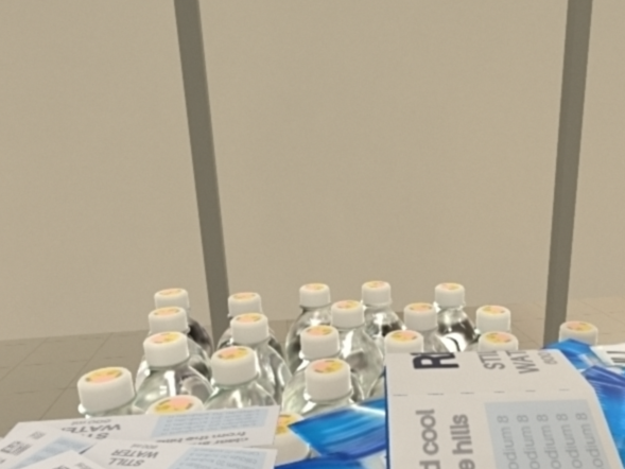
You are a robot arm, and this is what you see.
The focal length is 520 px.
Measured from the camera, the surface at (594, 372) is twenty-five centimetres away.
Measured from the camera, the surface at (220, 382) is thirty-five centimetres away.
Measured from the camera, the surface at (310, 340) is thirty-eight centimetres away.
Measured from the camera, the surface at (101, 462) is twenty-one centimetres away.
